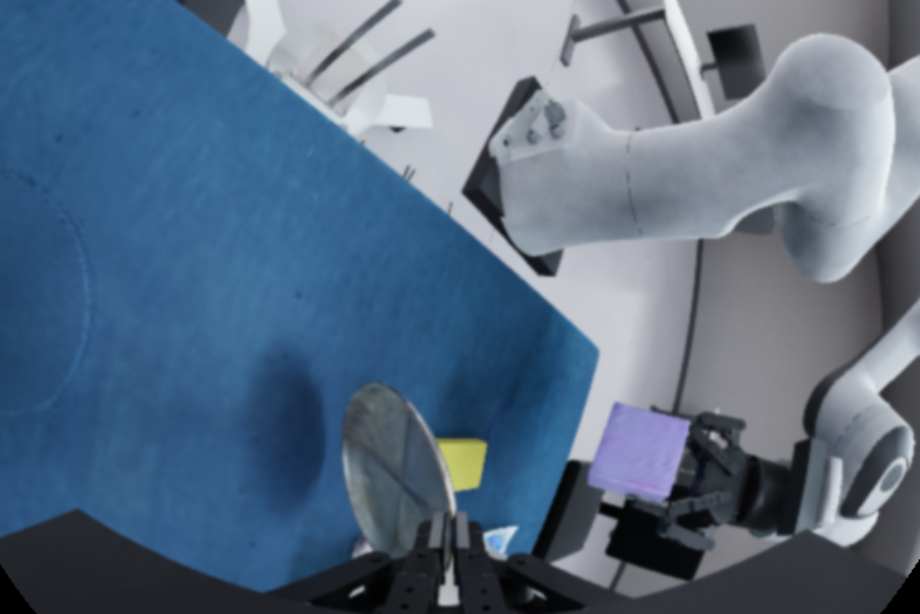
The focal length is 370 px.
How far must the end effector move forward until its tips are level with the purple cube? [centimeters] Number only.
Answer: 10.5
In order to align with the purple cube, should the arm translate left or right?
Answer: right
